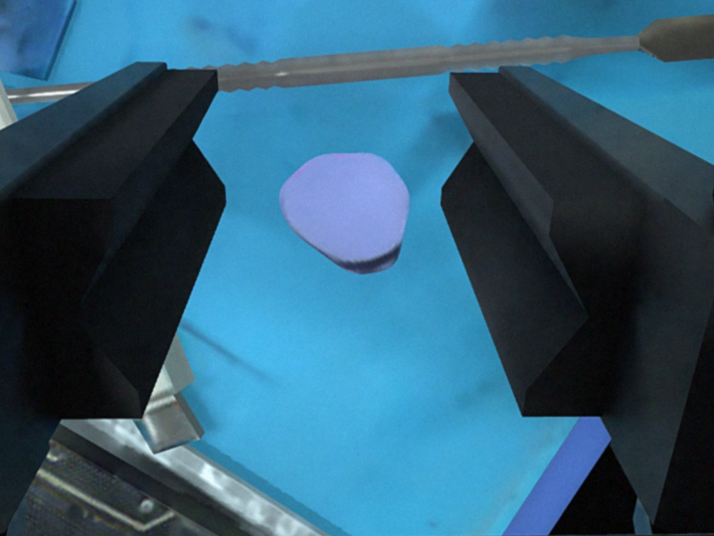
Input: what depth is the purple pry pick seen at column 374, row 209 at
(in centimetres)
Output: about 12.0 centimeters
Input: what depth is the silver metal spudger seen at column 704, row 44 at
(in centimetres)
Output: about 12.1 centimeters
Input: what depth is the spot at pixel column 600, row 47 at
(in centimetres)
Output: about 11.9 centimeters
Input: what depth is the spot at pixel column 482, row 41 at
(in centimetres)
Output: about 12.2 centimeters
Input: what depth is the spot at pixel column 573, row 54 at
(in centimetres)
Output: about 11.9 centimeters
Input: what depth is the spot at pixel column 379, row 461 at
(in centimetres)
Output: about 12.5 centimeters
